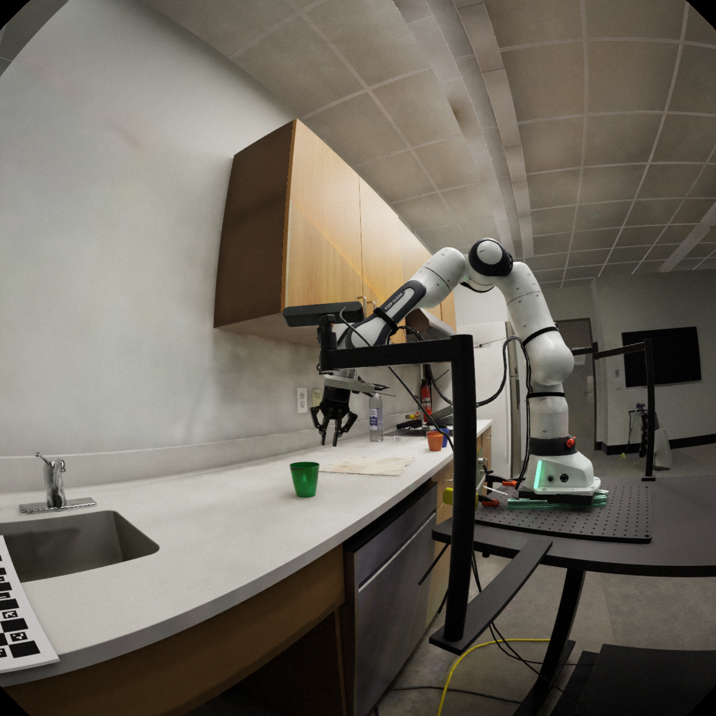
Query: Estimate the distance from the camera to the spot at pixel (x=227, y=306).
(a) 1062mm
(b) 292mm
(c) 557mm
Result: a
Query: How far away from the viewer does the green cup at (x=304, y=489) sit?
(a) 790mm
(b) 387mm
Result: a
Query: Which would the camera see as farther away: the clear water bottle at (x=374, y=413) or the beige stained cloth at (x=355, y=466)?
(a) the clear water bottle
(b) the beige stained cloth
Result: a
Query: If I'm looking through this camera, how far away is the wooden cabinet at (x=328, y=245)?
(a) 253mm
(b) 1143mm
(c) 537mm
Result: b
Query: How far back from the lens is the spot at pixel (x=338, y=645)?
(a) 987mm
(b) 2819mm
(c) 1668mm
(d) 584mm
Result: d
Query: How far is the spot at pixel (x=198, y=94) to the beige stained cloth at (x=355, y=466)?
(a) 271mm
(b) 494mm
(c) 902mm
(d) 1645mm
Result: d
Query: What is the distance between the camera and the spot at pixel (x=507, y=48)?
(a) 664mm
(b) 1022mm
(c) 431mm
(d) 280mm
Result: b
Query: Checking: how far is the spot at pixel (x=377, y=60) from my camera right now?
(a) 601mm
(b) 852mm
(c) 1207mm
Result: c
